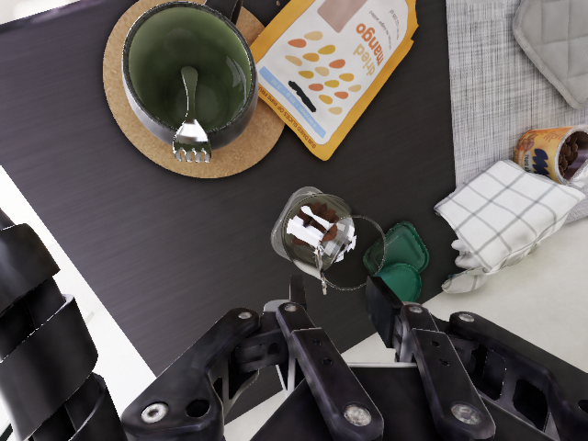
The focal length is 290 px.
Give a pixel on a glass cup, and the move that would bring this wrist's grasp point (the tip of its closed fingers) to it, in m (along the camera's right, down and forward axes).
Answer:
(362, 253), offset (0.051, -0.005, 0.144)

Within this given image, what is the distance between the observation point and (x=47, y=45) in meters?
0.265

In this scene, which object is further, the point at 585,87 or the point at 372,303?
the point at 585,87

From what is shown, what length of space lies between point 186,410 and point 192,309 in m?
0.305

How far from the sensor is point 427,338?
0.316 feet

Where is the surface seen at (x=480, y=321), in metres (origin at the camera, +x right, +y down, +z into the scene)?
(0.075, 0.040, 0.116)

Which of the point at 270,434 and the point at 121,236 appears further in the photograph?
the point at 121,236

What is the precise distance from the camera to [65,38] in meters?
0.268

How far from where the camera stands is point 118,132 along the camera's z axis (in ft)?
0.967

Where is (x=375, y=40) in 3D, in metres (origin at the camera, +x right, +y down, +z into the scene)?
(0.087, -0.192, 0.311)

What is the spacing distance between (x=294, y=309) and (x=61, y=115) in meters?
0.306

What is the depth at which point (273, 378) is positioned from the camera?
407 millimetres

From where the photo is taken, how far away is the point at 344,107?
34.6 cm

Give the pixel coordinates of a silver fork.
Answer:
[186,137]

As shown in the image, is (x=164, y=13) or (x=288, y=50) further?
(x=288, y=50)

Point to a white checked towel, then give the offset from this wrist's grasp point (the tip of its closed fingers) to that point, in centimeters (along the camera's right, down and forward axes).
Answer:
(499, 236), offset (25.0, -1.9, 21.6)

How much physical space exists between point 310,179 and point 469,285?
0.291m

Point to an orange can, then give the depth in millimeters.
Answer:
(546, 149), 406 millimeters

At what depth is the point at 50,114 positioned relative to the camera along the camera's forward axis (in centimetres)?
27.6

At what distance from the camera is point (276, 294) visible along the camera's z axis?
0.382 m

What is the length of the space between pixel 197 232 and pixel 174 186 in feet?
0.193
